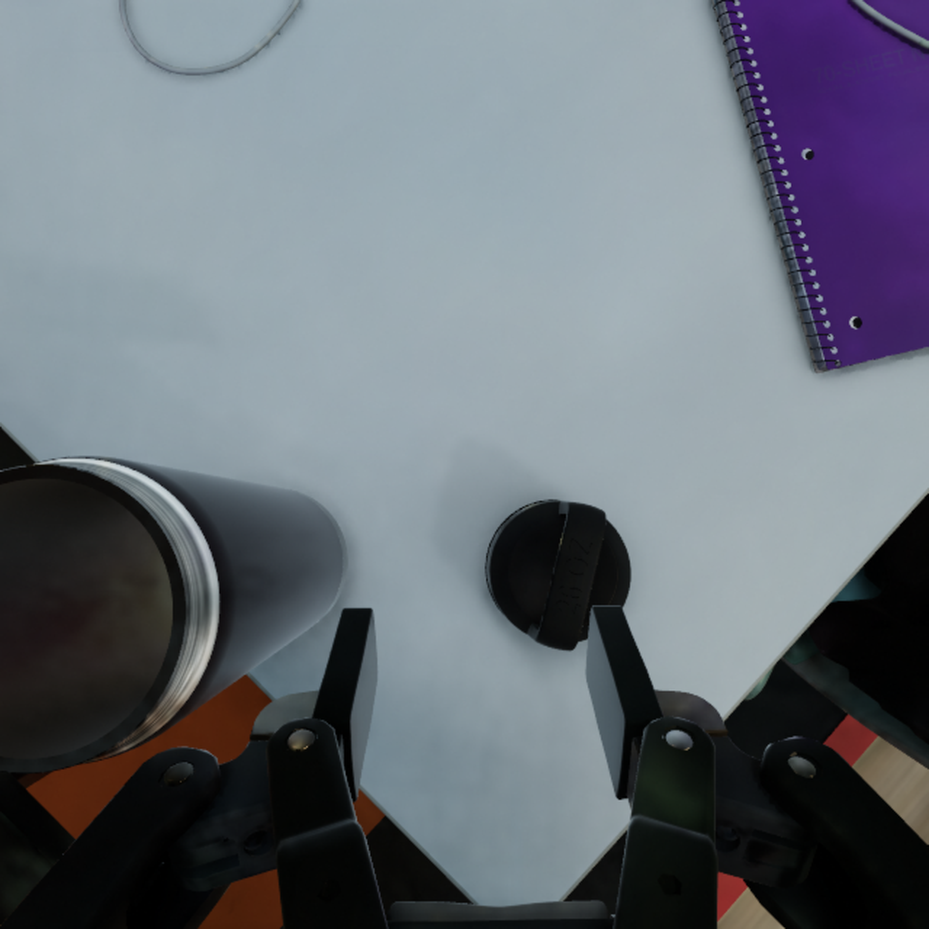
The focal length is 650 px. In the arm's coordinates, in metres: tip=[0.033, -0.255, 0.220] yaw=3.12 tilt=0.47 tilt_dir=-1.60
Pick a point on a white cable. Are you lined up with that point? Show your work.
White cable: pixel (206, 71)
Spot straight below the gripper: (470, 569)
Error right in the picture ≈ -0.162 m
Error up in the picture ≈ 0.305 m
Picture right, in the arm's axes = (cos(yaw), sin(yaw)) = (cos(3.12), sin(3.12)) = (-1.000, 0.022)
Picture up, in the arm's axes = (-sin(yaw), cos(yaw)) = (-0.022, -1.000)
Move = error right × picture right + error up × picture up = -0.162 × (-1.000, 0.022) + 0.305 × (-0.022, -1.000) = (0.155, -0.309) m
Goal = tip + move = (0.033, -0.255) + (0.155, -0.309) = (0.188, -0.564) m
Length of the move = √(0.155² + (-0.309)²) = 0.346 m
Lined up (within 0.02 m)? 0.346 ≥ 0.02, so no
